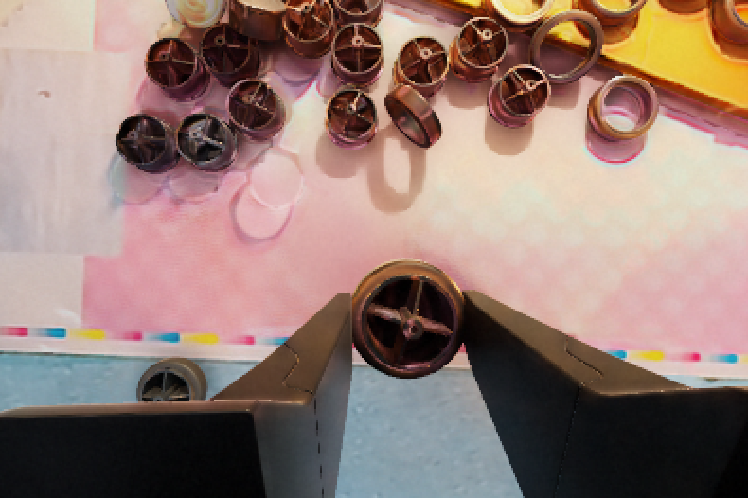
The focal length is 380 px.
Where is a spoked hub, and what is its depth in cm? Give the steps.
Pixel: (411, 341)
Opposite edges: (361, 322), (458, 322)
Apparent span = 458 - 361 = 97 px
Actual span ≈ 2.6 cm
Depth = focal length · actual span / apparent span = 380 · 2.6 / 97 = 10.2 cm
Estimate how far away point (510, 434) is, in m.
0.080
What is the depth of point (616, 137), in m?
0.194
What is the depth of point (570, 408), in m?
0.060
